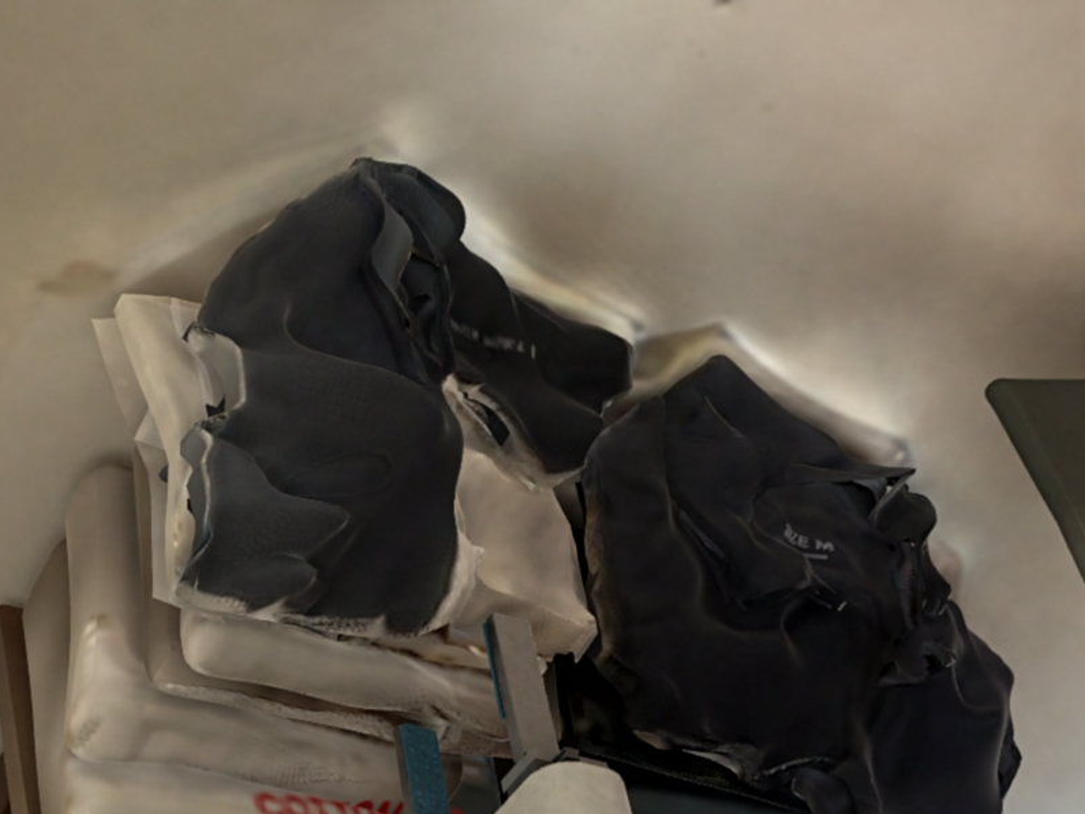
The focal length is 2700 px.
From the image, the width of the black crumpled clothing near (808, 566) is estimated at 0.17 m.
